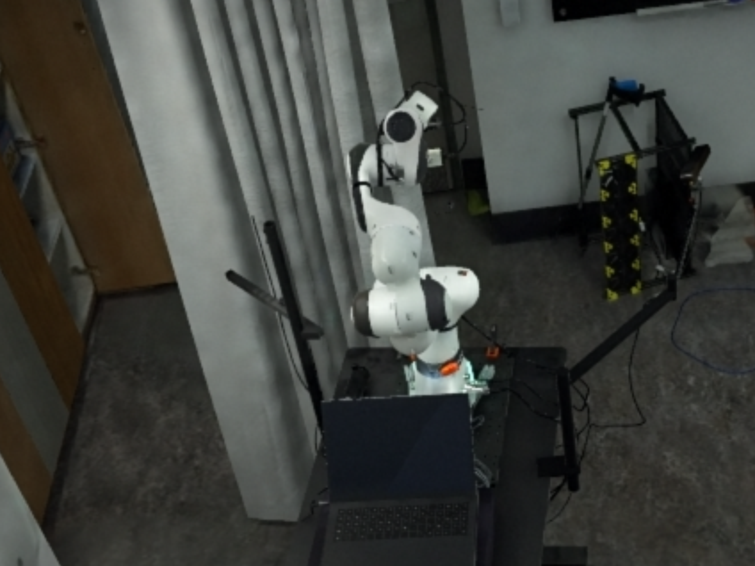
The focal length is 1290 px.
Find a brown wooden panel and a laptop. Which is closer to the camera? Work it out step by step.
Brown wooden panel: at (63, 89), depth ≈ 439.8 cm
Laptop: at (426, 479), depth ≈ 294.4 cm
Depths: 294.4 < 439.8
Closer to the camera: laptop
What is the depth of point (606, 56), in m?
4.64
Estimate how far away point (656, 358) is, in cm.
463.1
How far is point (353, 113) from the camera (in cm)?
323.5
